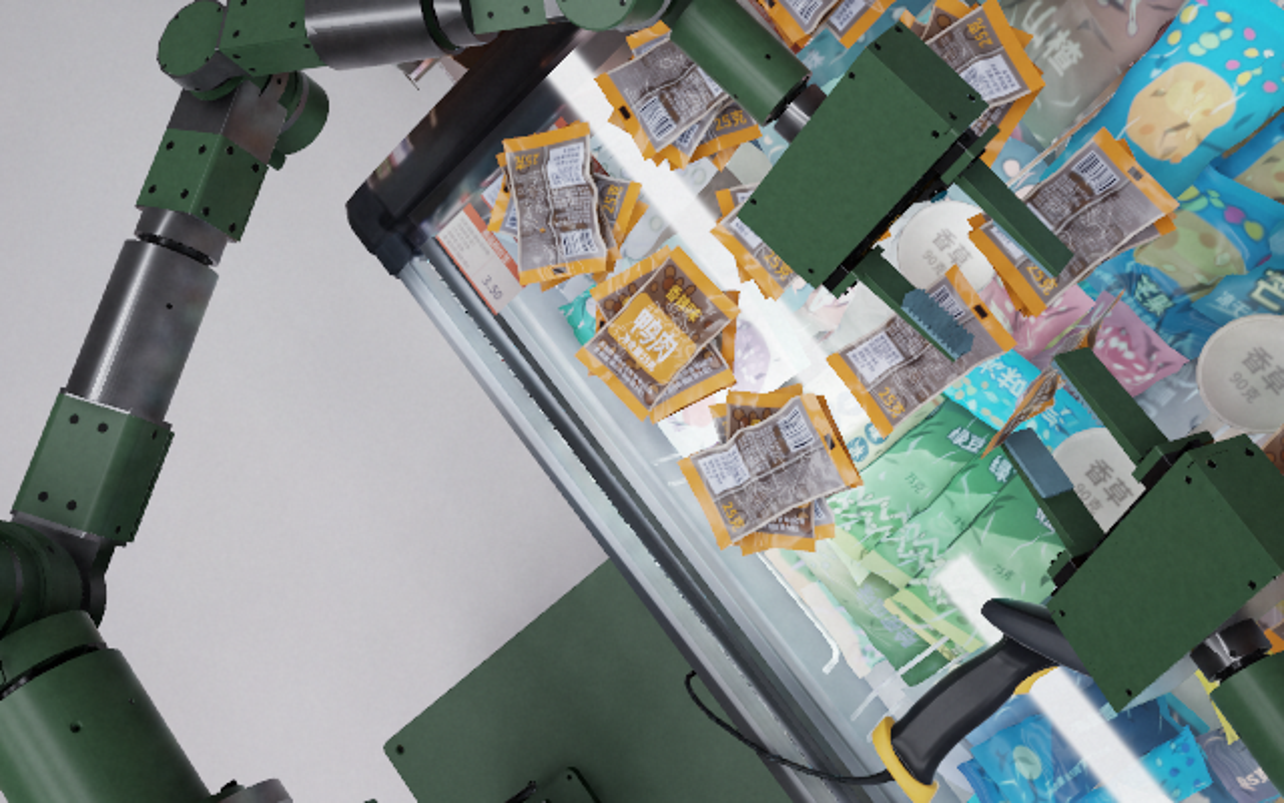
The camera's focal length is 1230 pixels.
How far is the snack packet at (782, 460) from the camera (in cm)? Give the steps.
Actual size ≈ 11.3 cm
Edges: (699, 503), (834, 434)
Size in pixels = √((834 − 699)² + (503 − 434)²) = 152 px
Distance from the camera = focal length × actual size / size in pixels = 1230 × 11.3 / 152 = 91.4 cm
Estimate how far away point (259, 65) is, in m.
0.827
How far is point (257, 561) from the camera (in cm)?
196.6
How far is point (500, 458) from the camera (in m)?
1.851
